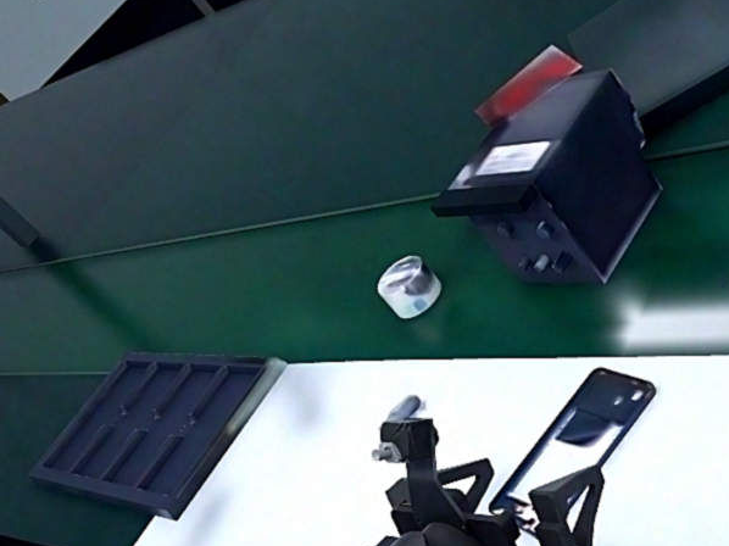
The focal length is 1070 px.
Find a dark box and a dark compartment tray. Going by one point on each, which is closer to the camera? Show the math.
Dark box: at (530, 171), depth ≈ 100.6 cm
Dark compartment tray: at (189, 404), depth ≈ 137.7 cm
Comparison: 100.6 < 137.7
Closer: dark box
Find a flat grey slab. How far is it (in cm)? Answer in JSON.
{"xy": [695, 48], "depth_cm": 121.5}
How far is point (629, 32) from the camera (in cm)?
133.8
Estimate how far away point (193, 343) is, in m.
1.526
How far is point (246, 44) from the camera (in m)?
2.495
